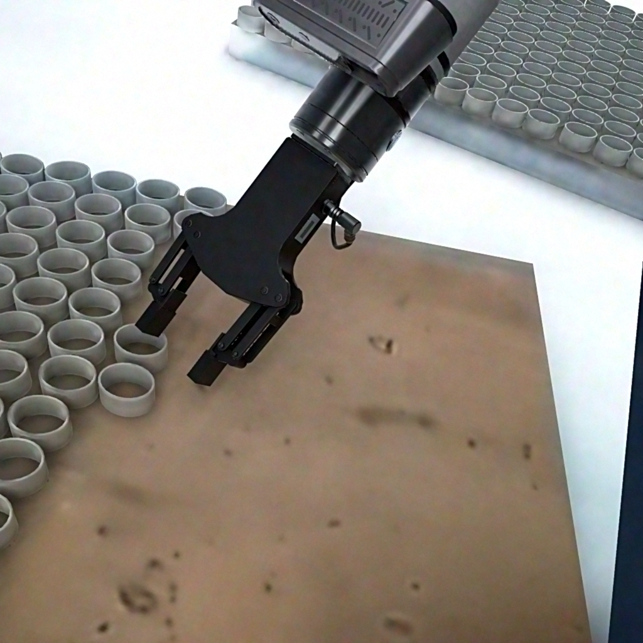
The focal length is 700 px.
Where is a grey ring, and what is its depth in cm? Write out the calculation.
Location: (129, 372)
Endpoints: (99, 389), (155, 389)
Size in the image = 155 - 99 = 56 px
True size ≈ 3.3 cm
Depth = focal length · true size / size in the image = 700 · 3.3 / 56 = 41.2 cm
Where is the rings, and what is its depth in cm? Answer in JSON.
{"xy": [29, 241], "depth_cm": 49.9}
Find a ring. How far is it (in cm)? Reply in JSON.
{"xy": [26, 489], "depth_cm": 37.9}
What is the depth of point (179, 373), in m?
0.457
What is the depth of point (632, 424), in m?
1.586
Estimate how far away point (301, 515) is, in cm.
40.1
